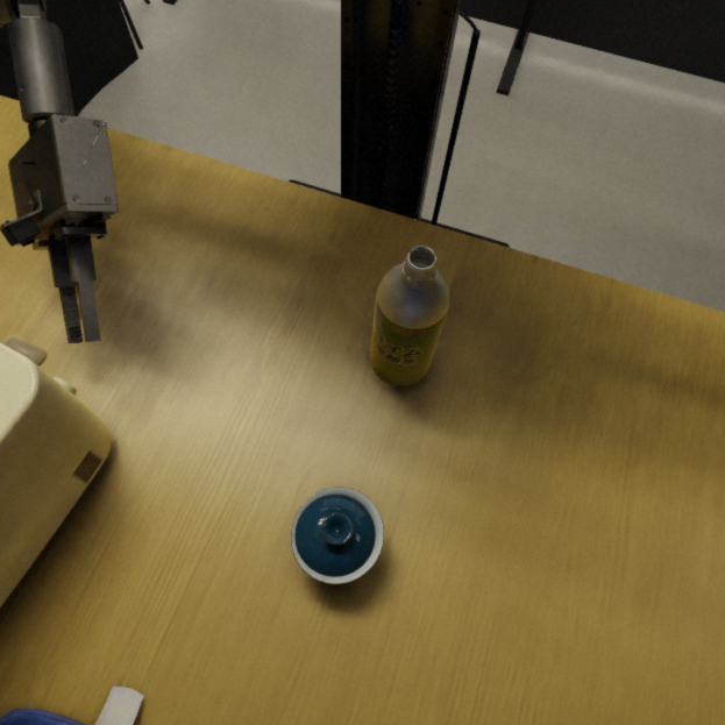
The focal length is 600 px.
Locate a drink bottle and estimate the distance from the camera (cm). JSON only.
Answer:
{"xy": [403, 355], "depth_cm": 56.8}

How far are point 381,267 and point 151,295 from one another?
266 mm

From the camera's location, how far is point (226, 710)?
511 mm

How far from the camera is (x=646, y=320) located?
2.259ft

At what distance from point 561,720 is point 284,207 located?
61.2 cm

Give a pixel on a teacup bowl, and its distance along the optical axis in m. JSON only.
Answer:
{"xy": [335, 580], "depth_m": 0.513}

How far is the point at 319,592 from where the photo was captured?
0.553m

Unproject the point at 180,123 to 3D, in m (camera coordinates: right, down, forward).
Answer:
(-0.545, -0.716, 1.789)

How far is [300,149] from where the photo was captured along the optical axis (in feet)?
5.786

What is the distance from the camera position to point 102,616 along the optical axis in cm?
53.8

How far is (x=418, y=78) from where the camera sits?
2.669ft

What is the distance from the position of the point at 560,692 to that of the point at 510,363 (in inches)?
12.59

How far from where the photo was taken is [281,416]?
0.624 metres

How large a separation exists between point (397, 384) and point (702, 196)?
1.553 m

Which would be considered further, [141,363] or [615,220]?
[615,220]

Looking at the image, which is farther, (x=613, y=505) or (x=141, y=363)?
(x=141, y=363)

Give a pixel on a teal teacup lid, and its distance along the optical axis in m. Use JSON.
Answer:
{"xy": [331, 532], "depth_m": 0.510}

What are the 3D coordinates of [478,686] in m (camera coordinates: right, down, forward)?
(0.103, 0.285, 0.525)

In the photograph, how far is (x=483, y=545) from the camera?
576 millimetres

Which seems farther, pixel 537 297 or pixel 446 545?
pixel 537 297
